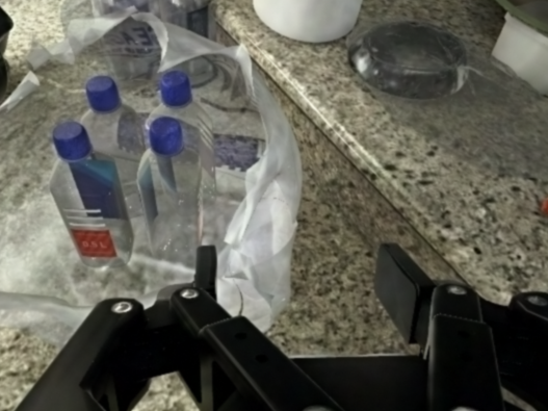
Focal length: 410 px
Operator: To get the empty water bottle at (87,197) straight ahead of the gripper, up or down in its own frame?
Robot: Down
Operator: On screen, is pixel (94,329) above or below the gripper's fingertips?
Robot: Below
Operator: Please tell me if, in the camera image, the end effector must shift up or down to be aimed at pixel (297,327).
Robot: Down
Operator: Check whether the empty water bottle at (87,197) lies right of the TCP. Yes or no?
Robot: No
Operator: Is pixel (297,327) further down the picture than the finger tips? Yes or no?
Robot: Yes
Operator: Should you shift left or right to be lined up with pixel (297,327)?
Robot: Right
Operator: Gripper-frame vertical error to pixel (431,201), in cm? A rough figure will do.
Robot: 5 centimetres down
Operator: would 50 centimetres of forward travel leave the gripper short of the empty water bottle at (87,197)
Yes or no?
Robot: No
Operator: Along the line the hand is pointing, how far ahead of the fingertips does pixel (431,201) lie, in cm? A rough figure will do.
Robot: 25 centimetres
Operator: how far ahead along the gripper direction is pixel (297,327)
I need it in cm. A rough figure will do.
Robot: 24 centimetres
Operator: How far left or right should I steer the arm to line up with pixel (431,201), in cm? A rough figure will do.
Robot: 19 centimetres to the right
